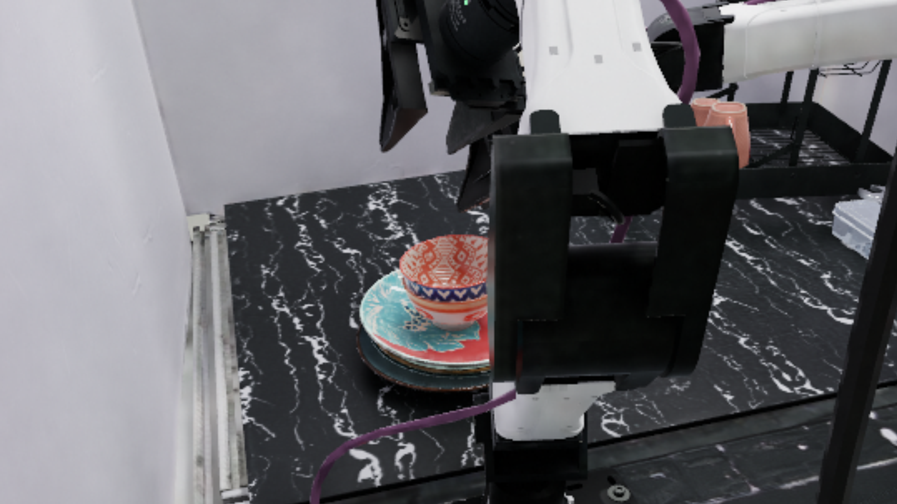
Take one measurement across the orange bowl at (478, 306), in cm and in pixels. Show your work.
True size: about 7.8 cm
Edge pixels: (411, 301), (482, 315)
Size in the image = sqrt((482 - 411)^2 + (315 - 301)^2) = 72 px
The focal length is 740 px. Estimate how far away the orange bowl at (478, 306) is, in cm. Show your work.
Distance = focal length * true size / size in the image = 740 * 7.8 / 72 = 80.2 cm
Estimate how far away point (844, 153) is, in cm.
122.3
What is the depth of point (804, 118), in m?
1.047
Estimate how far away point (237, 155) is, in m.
1.194
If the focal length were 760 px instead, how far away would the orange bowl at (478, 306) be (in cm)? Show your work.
Distance = focal length * true size / size in the image = 760 * 7.8 / 72 = 82.3 cm
